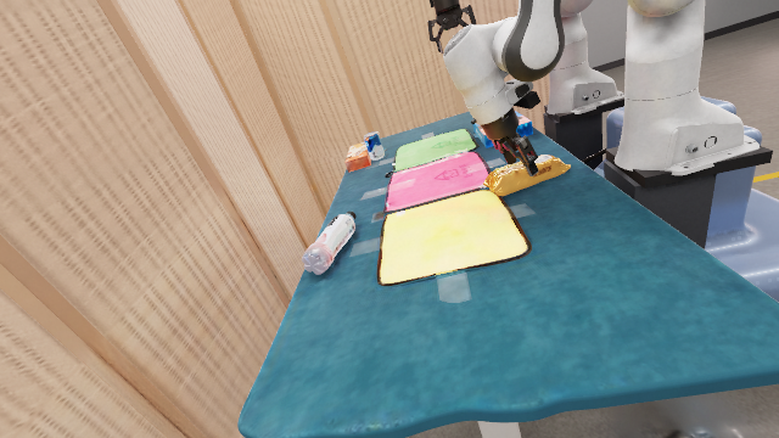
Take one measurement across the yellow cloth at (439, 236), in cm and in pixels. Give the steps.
Actual size ≈ 28.2 cm
Endpoints: (383, 251), (512, 219)
Size in the image = √((512 - 383)² + (251 - 219)²) = 133 px
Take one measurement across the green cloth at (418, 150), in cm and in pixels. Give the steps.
Actual size ≈ 35.5 cm
Endpoints: (380, 162), (469, 135)
Size in the image = √((469 - 380)² + (162 - 135)²) = 93 px
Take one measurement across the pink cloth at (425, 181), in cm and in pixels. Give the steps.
Actual size ≈ 29.7 cm
Endpoints: (388, 191), (485, 166)
Size in the image = √((485 - 388)² + (191 - 166)²) = 100 px
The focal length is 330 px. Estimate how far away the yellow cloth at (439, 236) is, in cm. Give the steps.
Depth = focal length × actual size / size in the image = 330 × 28.2 / 133 = 70.0 cm
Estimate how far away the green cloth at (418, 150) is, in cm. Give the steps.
Depth = focal length × actual size / size in the image = 330 × 35.5 / 93 = 126.0 cm
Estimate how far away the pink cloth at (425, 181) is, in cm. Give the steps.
Depth = focal length × actual size / size in the image = 330 × 29.7 / 100 = 98.0 cm
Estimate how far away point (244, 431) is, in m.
0.464
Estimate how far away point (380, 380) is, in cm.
46.7
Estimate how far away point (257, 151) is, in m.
1.656
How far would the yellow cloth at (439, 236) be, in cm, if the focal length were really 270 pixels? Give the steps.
Depth = focal length × actual size / size in the image = 270 × 28.2 / 133 = 57.2 cm
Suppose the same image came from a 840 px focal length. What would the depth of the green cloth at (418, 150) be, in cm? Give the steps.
Depth = focal length × actual size / size in the image = 840 × 35.5 / 93 = 320.6 cm
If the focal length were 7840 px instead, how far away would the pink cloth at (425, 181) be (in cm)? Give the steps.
Depth = focal length × actual size / size in the image = 7840 × 29.7 / 100 = 2328.5 cm
